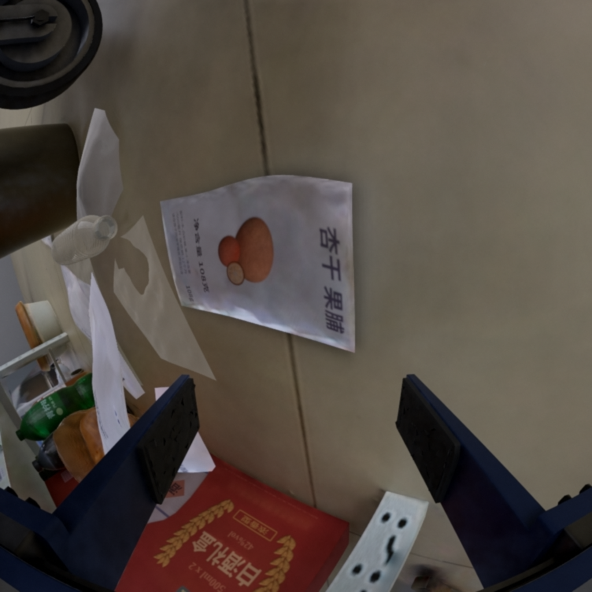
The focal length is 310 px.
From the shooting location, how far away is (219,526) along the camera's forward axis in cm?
32.9

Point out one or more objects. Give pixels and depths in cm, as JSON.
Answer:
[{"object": "white metal shelf rack", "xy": [383, 566], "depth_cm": 18.0}, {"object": "white snack packet", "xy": [304, 265], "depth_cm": 19.6}, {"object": "white sheet", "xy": [107, 418], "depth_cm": 38.7}]

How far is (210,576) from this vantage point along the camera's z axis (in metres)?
0.256

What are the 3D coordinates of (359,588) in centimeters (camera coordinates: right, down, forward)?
(5.2, 23.6, 16.4)

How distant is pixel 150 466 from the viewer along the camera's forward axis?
2.92 inches

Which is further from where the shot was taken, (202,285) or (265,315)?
(202,285)

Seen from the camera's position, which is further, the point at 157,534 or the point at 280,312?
the point at 157,534

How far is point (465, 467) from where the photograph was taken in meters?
0.067

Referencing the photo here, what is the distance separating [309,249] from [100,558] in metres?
0.180

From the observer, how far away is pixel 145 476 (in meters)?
0.073

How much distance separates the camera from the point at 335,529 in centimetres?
31.2

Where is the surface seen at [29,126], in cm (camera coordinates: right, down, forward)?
(-42.8, -27.2, 30.8)

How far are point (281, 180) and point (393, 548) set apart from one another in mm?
309

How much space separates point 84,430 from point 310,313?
612 mm

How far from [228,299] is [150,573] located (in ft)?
1.237

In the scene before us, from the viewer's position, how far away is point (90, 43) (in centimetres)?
21.0

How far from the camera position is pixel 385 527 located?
21.8 cm

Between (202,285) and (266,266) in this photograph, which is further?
(202,285)
